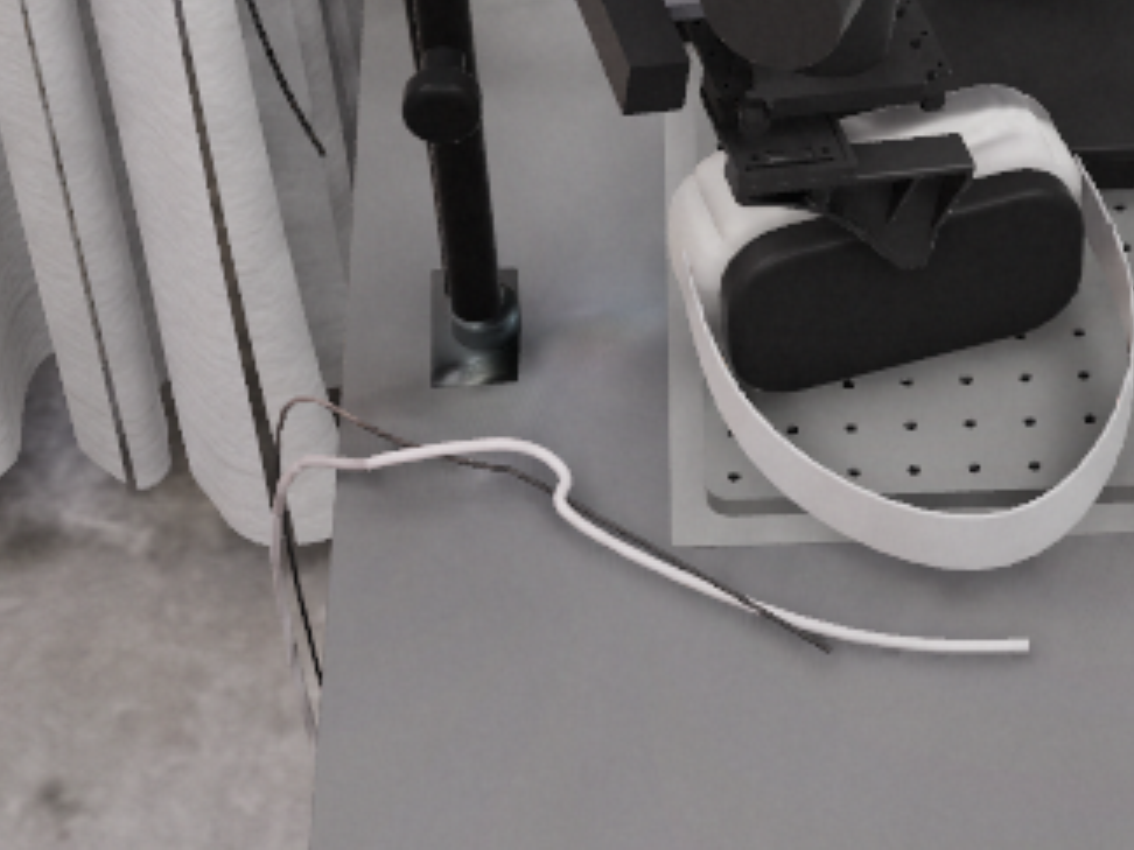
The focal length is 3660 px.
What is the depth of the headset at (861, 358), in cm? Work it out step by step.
True span ≈ 18.9 cm
Endpoints: (714, 398), (1133, 285)
Apparent span = sqrt((1133 - 714)^2 + (398 - 285)^2) = 434 px
Depth = focal length * true span / apparent span = 3660 * 18.9 / 434 = 159.4 cm
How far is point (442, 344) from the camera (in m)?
1.65
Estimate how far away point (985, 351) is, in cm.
160.1
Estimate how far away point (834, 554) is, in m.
1.54
